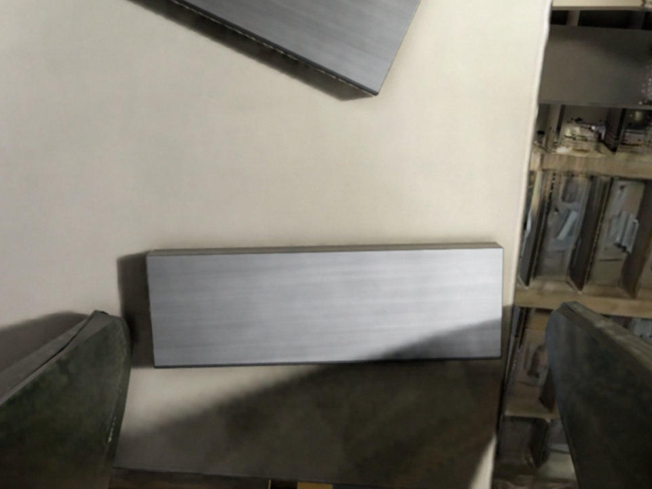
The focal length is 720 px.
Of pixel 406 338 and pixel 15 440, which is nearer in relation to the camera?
pixel 15 440

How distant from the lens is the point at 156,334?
0.473 ft

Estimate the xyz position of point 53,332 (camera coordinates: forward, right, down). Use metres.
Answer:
(0.151, -0.056, 0.018)

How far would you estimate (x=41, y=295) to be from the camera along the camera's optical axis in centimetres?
15.0

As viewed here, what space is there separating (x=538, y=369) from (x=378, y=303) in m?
0.435

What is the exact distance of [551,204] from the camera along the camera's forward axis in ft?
1.626

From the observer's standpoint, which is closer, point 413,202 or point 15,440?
point 15,440

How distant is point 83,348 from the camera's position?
0.123 meters

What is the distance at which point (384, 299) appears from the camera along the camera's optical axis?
14.2 centimetres

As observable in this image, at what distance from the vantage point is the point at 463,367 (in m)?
0.151

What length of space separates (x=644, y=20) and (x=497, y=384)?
361mm

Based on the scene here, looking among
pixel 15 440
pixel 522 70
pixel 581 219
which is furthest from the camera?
pixel 581 219

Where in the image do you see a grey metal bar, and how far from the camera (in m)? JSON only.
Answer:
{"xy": [413, 314], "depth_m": 0.143}

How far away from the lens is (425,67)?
0.140 metres

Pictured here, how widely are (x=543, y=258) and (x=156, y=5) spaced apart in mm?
419

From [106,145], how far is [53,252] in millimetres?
24

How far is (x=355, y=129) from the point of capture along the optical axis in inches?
5.62

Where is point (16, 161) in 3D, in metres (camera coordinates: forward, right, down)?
(0.145, -0.061, -0.016)
